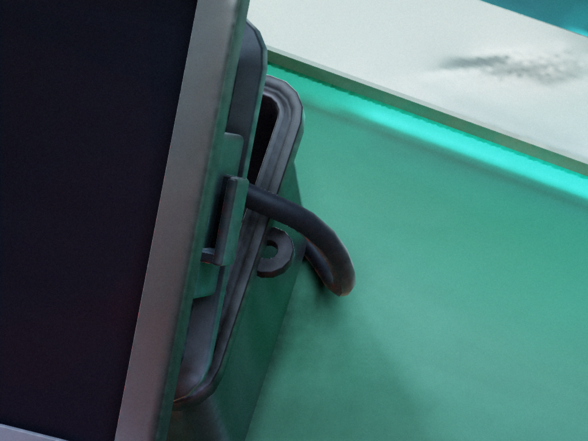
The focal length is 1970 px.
Operator: Taking 19 centimeters as the threshold, is the spot at (x=3, y=346) beyond it from the camera? Return a boolean.
Robot: True
Operator: Taking 70 centimeters as the threshold, is the spot at (x=91, y=76) beyond it from the camera? Return a boolean.
Robot: False
Operator: Taking 30 centimeters as the threshold, is the spot at (x=446, y=414) beyond it from the camera? Return a boolean.
Robot: True
Operator: Taking 60 centimeters as the threshold, is the spot at (x=105, y=267) beyond it from the camera? Return a boolean.
Robot: False
Operator: Taking 90 centimeters as the threshold, is the spot at (x=137, y=36) beyond it from the camera? Return a boolean.
Robot: False
Operator: Taking 60 centimeters as the threshold, is the spot at (x=149, y=255) beyond it from the camera? Return a boolean.
Robot: False
Operator: Where along the depth axis is the spot at (x=573, y=48), counting from the camera (centimetres)?
Robot: 61.1 centimeters.
